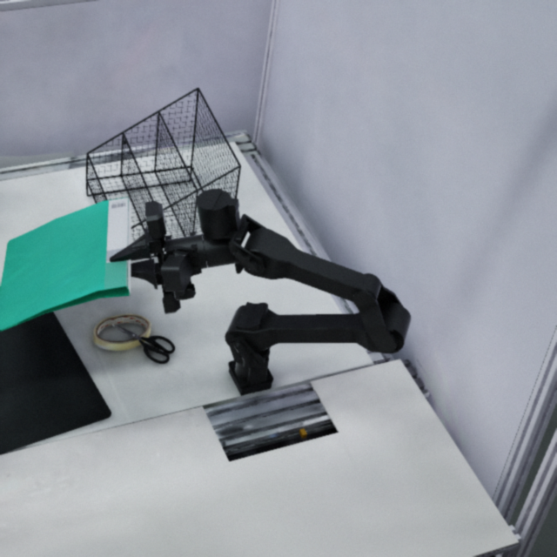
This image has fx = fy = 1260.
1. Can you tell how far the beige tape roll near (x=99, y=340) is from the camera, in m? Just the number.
2.30
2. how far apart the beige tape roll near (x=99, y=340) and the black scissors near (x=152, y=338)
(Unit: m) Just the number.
0.10
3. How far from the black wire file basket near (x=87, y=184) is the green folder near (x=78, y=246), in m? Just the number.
0.44
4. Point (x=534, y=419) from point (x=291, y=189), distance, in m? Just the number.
0.96
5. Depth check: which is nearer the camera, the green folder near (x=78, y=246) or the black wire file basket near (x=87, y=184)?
green folder
